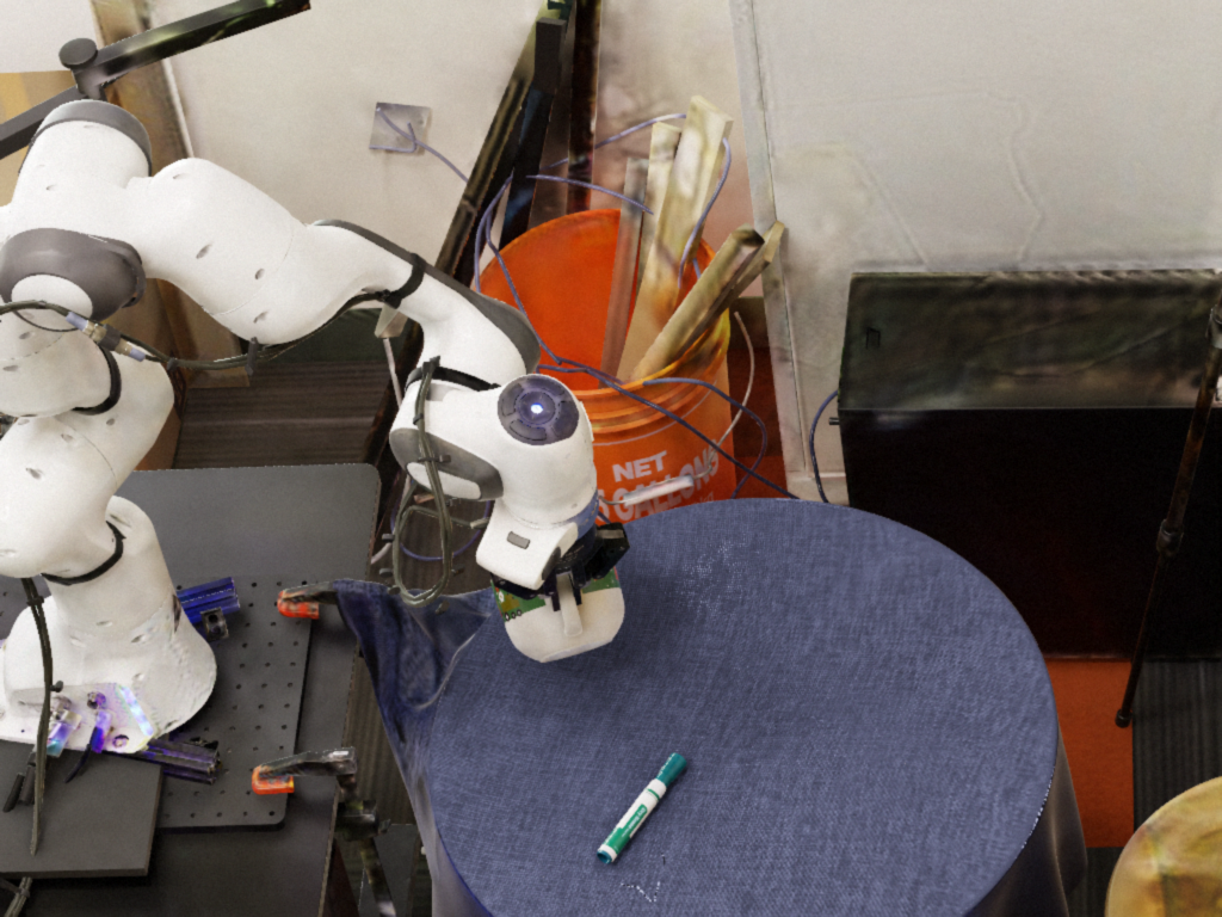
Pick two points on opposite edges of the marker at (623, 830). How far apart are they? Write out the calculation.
True size ≈ 9.7 cm
Opposite edges: (601, 860), (661, 782)
Apparent size = √((661 − 601)² + (860 − 782)²) = 98 px
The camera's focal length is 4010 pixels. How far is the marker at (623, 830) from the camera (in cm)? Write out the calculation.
Distance from the camera = focal length × true size ÷ apparent size = 4010 × 9.7 ÷ 98 = 396.9 cm
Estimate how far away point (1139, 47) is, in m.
4.334
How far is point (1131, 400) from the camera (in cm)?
443.0
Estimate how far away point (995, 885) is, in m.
3.695
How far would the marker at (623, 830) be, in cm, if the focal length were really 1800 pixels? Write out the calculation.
Distance from the camera = focal length × true size ÷ apparent size = 1800 × 9.7 ÷ 98 = 178.2 cm
